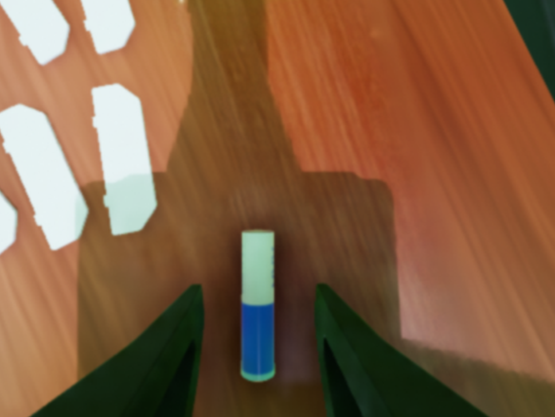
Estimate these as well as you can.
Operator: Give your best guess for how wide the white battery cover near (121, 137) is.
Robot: Roughly 1.6 cm
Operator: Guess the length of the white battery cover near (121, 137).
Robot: Roughly 5.2 cm
